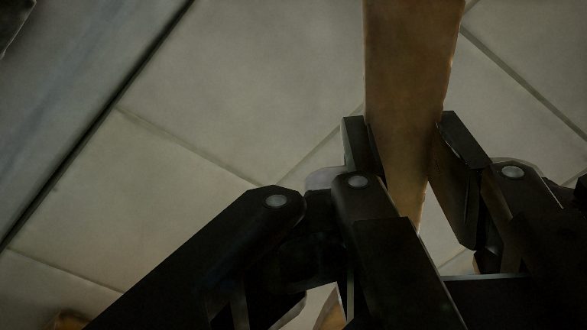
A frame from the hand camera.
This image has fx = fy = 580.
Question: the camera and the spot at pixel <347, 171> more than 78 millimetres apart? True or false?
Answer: true

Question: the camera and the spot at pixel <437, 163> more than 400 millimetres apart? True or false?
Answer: false

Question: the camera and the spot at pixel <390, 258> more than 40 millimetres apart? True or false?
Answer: true

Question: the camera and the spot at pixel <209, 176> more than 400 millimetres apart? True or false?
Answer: false

